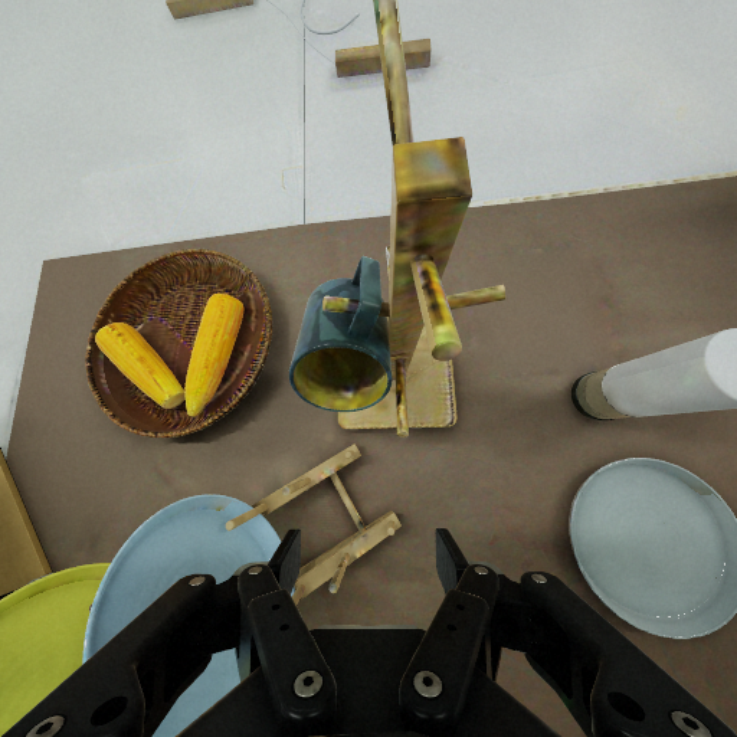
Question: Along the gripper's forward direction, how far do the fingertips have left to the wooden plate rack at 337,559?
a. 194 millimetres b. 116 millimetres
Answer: a. 194 millimetres

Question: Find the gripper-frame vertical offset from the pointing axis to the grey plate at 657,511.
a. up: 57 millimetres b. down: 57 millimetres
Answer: b. down: 57 millimetres

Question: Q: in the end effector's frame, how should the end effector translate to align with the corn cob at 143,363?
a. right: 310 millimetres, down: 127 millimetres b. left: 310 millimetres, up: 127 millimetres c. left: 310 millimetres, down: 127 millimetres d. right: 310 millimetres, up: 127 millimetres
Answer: b. left: 310 millimetres, up: 127 millimetres

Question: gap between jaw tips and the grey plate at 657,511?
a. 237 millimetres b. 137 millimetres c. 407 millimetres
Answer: c. 407 millimetres

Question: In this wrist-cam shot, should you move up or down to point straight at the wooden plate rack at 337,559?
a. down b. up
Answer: a. down

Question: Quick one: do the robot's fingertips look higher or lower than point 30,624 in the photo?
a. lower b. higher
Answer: b. higher

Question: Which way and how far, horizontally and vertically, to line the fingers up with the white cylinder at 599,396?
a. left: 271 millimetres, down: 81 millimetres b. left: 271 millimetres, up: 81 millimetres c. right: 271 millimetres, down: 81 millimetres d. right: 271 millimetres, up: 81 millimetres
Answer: d. right: 271 millimetres, up: 81 millimetres

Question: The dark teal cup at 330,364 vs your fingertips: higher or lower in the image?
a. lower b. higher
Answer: b. higher

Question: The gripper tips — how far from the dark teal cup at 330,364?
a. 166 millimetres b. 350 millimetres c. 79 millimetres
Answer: a. 166 millimetres

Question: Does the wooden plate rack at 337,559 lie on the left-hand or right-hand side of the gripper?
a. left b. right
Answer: a. left

